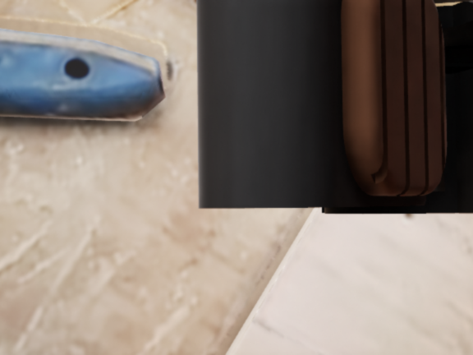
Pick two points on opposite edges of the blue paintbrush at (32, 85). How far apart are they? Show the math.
Real size: about 2.6 cm
Edges: (32, 117), (34, 32)
Size in pixels = sqrt((34 - 32)^2 + (117 - 32)^2) = 85 px
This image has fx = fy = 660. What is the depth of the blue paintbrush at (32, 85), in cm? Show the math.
Depth = focal length * real size / size in pixels = 660 * 2.6 / 85 = 20.2 cm
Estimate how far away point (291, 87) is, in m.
0.045
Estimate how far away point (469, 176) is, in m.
0.065
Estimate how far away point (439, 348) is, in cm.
18.0
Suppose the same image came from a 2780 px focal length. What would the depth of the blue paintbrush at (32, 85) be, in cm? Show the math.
Depth = focal length * real size / size in pixels = 2780 * 2.6 / 85 = 85.0 cm
